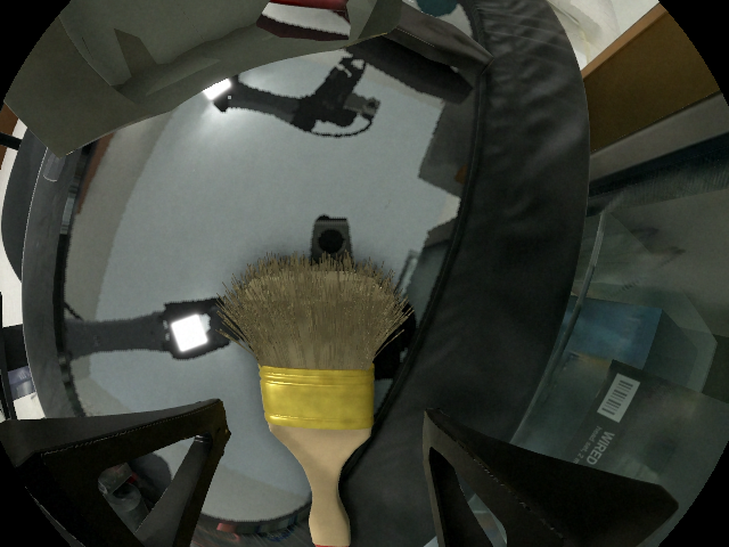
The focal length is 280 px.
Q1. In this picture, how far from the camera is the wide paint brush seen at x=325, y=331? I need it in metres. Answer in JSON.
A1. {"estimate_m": 0.096}

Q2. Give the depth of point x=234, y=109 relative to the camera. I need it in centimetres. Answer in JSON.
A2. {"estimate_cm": 11.6}

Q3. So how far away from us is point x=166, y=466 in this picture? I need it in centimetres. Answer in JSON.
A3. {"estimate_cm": 12.1}

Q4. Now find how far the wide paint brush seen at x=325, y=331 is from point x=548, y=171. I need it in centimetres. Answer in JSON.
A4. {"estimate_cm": 12.8}

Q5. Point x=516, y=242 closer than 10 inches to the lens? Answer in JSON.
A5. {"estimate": true}

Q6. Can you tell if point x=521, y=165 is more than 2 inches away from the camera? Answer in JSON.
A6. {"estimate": true}

